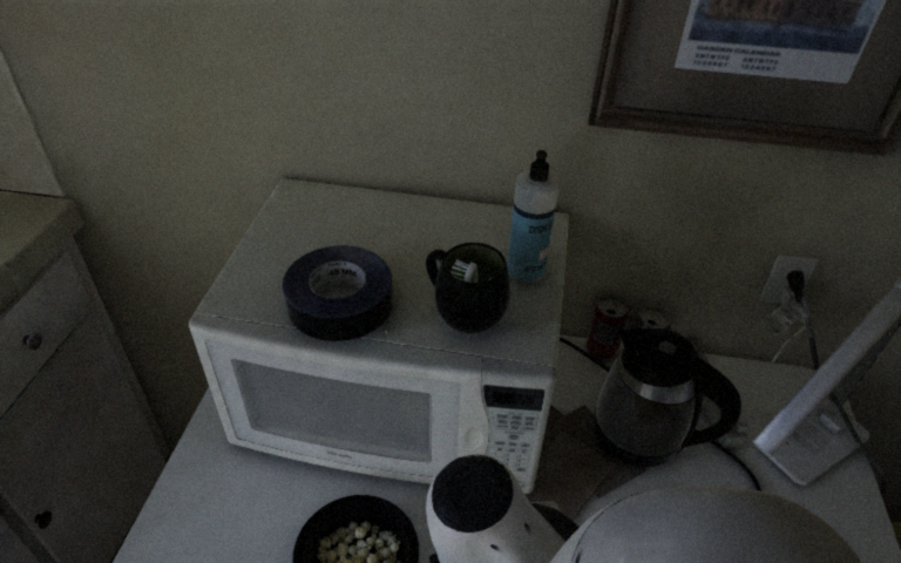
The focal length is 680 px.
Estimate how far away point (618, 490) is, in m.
1.13
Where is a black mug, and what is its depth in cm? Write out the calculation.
Pixel: (463, 307)
Opposite edges: (461, 244), (483, 332)
Apparent size = √((483 − 461)² + (332 − 244)²) = 91 px
Actual size ≈ 12.6 cm
Distance from the camera = focal length × actual size ÷ apparent size = 680 × 12.6 ÷ 91 = 94.2 cm
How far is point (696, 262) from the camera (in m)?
1.23
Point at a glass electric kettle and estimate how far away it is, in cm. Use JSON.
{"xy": [629, 418], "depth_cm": 109.8}
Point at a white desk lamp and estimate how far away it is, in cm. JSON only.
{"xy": [808, 408], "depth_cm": 100.1}
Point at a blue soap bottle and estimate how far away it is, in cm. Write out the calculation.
Pixel: (527, 257)
Opposite edges: (511, 224), (551, 229)
Apparent size = √((551 − 511)² + (229 − 224)²) = 40 px
Actual size ≈ 5.9 cm
Distance from the camera = focal length × actual size ÷ apparent size = 680 × 5.9 ÷ 40 = 100.3 cm
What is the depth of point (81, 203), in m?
1.38
